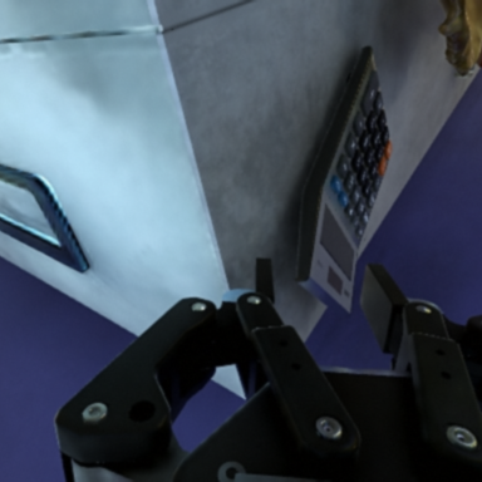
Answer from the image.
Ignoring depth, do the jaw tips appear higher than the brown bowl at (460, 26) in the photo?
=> No.
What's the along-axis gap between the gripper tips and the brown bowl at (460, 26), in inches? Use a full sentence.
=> The forward distance from the fingertips along the tool axis to the brown bowl at (460, 26) is 3.6 inches.
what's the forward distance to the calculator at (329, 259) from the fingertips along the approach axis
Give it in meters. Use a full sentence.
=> The remaining forward travel before the fingers are even with the calculator at (329, 259) is 0.039 meters.
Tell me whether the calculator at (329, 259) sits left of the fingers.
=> No
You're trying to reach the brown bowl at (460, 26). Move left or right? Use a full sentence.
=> Relative to the gripper, the brown bowl at (460, 26) is on the right.
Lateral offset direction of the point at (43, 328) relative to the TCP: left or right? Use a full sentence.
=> To reach the point at (43, 328), the hand has to go left.
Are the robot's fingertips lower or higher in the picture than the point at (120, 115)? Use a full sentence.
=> In the picture, the robot's fingertips appear lower than the point at (120, 115).
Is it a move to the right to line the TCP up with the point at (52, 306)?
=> No
